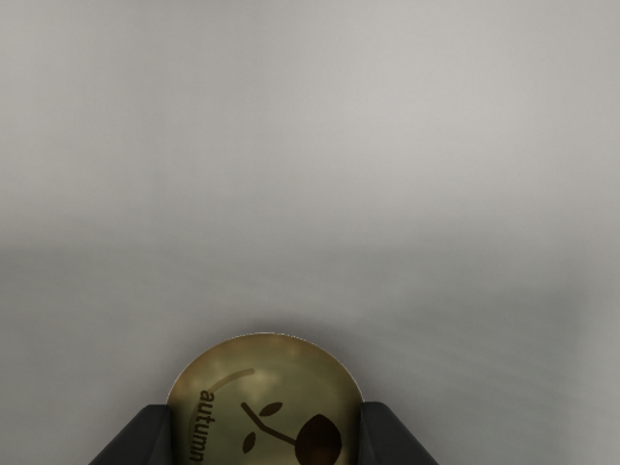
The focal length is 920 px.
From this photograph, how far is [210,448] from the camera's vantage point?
0.363 feet

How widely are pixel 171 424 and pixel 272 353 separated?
0.61 inches

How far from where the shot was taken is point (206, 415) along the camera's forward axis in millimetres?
109

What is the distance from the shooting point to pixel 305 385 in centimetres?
10.9

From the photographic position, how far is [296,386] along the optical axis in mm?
109

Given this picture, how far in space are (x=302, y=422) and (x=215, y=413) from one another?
0.034 ft

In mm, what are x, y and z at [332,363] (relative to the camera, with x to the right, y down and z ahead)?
(3, 16, 109)

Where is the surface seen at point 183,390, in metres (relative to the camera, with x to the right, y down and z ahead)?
(-0.015, 0.019, 0.109)

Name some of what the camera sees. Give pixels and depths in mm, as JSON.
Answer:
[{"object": "beige disc", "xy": [299, 399], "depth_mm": 109}]

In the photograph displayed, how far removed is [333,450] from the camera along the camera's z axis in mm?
111

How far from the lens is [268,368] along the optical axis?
108 millimetres

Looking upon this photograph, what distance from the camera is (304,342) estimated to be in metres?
0.109

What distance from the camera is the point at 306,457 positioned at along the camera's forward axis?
0.365 feet
